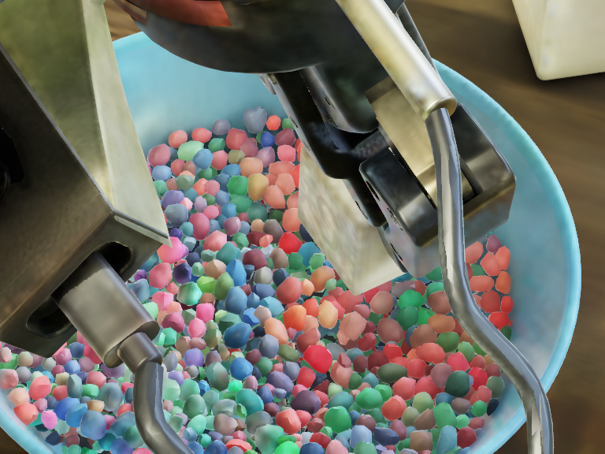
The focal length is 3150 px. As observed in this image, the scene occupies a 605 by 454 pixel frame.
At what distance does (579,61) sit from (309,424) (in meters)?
0.182

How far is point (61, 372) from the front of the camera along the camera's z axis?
856 millimetres

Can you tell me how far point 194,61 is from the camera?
68.7 centimetres

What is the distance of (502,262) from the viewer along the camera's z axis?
0.891 meters

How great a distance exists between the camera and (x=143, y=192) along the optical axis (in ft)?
2.054

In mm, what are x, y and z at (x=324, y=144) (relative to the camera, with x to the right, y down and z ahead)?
(5, -19, 732)

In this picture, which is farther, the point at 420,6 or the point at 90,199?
the point at 420,6

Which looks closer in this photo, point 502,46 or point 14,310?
point 14,310

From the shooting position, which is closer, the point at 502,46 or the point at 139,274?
the point at 139,274

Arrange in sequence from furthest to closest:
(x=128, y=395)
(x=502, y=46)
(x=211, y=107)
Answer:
(x=502, y=46) > (x=211, y=107) > (x=128, y=395)

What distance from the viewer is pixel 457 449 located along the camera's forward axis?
85.0 centimetres

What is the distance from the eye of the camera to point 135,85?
91.0 centimetres

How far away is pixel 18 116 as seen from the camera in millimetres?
627

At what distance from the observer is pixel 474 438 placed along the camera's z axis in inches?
33.56

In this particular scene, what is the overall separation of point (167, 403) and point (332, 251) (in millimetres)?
71

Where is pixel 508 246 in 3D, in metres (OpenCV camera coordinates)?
(0.058, 0.005, 0.892)

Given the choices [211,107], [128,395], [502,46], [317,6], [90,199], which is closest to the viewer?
[90,199]

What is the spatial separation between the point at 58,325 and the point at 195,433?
22.0 cm

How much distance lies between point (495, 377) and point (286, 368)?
0.190ft

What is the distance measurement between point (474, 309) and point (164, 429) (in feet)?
0.212

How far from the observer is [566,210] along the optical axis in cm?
87.1

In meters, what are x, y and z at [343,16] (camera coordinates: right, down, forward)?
(0.009, -0.045, 0.672)

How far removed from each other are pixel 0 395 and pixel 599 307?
0.636ft
